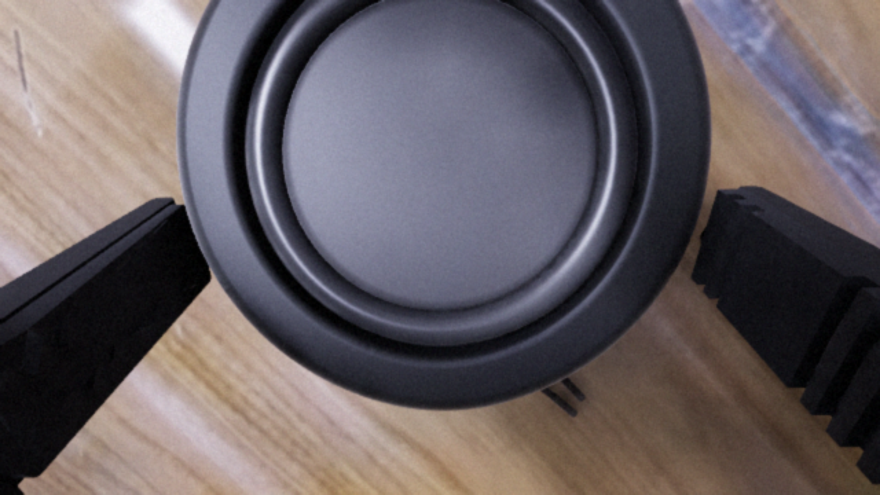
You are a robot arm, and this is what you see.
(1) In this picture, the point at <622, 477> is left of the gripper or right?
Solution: My answer: right.
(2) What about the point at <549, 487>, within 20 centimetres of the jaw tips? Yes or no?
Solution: yes
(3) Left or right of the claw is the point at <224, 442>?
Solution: Left, no doubt.
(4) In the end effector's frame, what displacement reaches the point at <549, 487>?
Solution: Go 0.043 metres to the right, 0.141 metres down and 0.045 metres forward.
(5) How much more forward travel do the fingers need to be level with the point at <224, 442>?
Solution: Something like 0.053 metres.
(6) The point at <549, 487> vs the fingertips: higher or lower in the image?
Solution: In the image, the point at <549, 487> appears lower than the fingertips.
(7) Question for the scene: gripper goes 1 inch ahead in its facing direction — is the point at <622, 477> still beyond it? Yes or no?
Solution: yes
